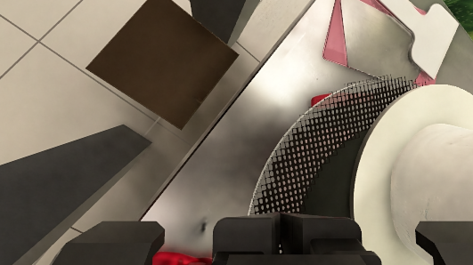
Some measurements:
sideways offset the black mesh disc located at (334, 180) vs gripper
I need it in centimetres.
5.0 cm to the right

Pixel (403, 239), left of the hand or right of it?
Right

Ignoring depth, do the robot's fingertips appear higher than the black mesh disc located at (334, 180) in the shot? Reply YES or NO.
NO

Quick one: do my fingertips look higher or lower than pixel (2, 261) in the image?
Higher

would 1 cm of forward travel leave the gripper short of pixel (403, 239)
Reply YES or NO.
YES

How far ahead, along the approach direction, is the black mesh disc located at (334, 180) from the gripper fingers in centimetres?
1.4 cm

